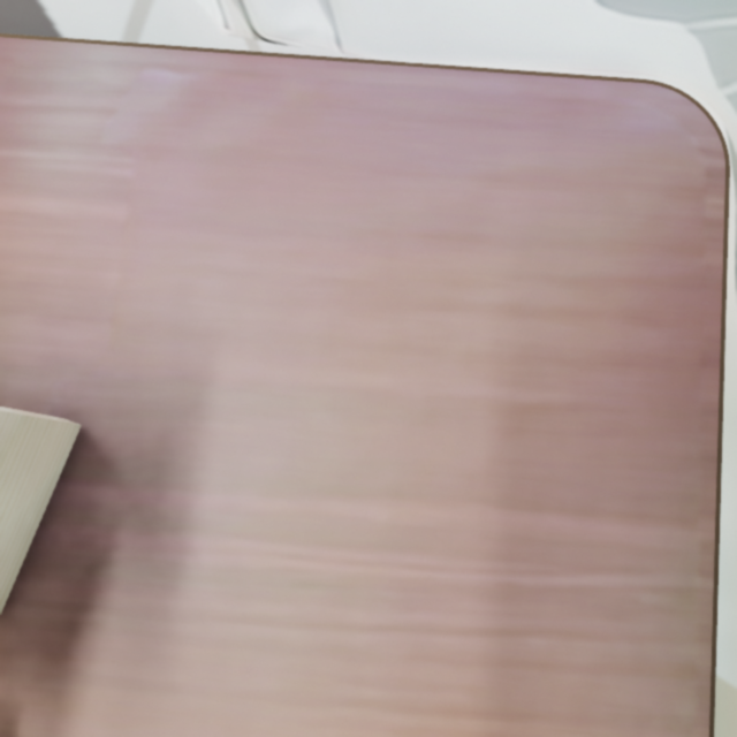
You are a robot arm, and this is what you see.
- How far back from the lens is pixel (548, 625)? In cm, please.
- It's 36.6 cm away.
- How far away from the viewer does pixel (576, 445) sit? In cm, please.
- Around 37.6 cm.
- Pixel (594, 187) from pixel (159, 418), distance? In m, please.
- Around 0.226 m, point to point.
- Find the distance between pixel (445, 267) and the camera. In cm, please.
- Its depth is about 38.8 cm.
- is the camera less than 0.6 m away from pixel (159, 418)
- yes
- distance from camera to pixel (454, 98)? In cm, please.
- Approximately 39.9 cm.
